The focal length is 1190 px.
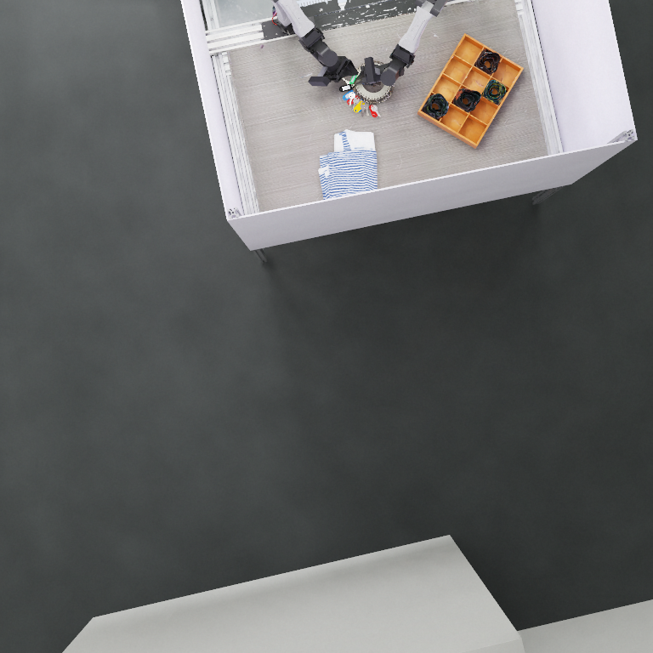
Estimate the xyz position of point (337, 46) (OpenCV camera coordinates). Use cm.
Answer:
(4.3, -105.8, 449.2)

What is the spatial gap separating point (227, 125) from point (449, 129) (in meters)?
0.84

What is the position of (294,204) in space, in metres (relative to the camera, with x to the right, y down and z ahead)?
(-0.120, -0.459, 4.477)

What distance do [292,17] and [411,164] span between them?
0.72 m

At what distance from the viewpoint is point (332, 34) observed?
449.3 cm

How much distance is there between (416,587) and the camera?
4.28m

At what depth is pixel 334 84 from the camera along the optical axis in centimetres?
448.8

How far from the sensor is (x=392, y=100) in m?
4.49

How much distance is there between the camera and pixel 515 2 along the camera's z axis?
450.9 centimetres

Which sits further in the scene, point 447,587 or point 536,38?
point 536,38

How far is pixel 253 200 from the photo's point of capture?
4490 millimetres

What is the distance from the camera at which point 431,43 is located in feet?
14.74

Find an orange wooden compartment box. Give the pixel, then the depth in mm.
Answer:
[470,129], 4480 mm

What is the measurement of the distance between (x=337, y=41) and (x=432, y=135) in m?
0.51

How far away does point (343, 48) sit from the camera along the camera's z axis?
4.49 meters

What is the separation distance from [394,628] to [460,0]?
7.637ft

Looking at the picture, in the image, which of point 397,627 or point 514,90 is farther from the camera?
point 514,90

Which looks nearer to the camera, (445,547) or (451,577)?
(451,577)
